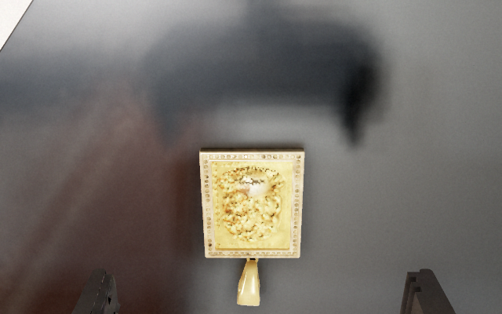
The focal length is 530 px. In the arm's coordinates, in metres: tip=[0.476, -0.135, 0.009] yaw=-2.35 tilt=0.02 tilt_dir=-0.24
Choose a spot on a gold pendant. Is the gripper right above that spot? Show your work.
Gold pendant: at (239, 223)
Where the gripper would land: (261, 196)
Error right in the picture: about -0.009 m
Error up in the picture: about -0.011 m
Picture right, in the arm's axes = (cos(yaw), sin(yaw)) = (cos(-2.35), sin(-2.35)) = (-0.703, -0.711)
Picture up, in the arm's axes = (-sin(yaw), cos(yaw)) = (0.711, -0.703)
Move = error right * picture right + error up * picture up = -0.009 * (-0.703, -0.711) + (-0.011) * (0.711, -0.703) = (-0.001, 0.014) m
Goal = tip + move = (0.476, -0.135) + (-0.001, 0.014) = (0.475, -0.121) m
Length of the move = sqrt((-0.001)^2 + 0.014^2) = 0.014 m
Lined up (within 0.02 m)? 0.014 < 0.02, so yes
